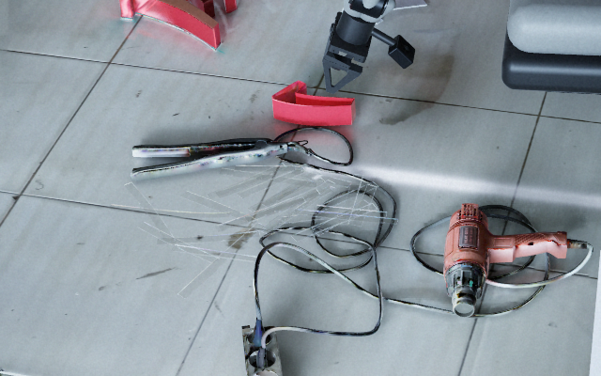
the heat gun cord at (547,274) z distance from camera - 2.47 m
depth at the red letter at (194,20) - 3.03 m
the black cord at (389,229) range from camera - 2.57 m
